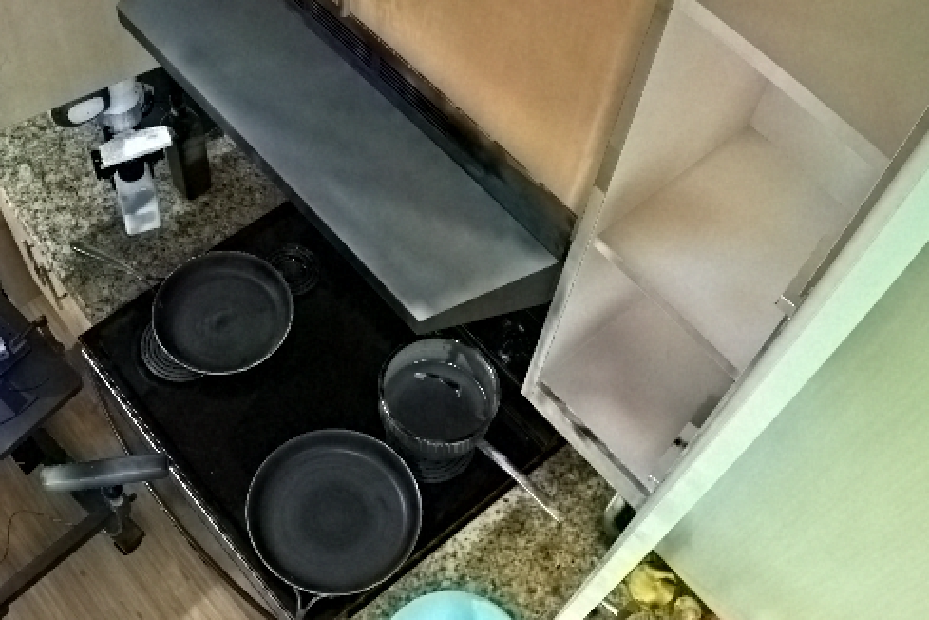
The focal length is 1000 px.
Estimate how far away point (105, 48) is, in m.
1.452
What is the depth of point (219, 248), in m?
2.025
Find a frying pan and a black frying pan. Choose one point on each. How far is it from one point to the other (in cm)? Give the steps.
Frying pan: pixel (371, 516), depth ≈ 179.1 cm
Black frying pan: pixel (228, 328), depth ≈ 193.5 cm
Gap in the image plane ≈ 45.2 cm
Depth gap = 193.5 - 179.1 = 14.4 cm
Distance = sqrt(gap in the image plane^2 + depth gap^2) = sqrt(45.2^2 + 14.4^2) = 47.4 cm
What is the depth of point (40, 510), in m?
2.745
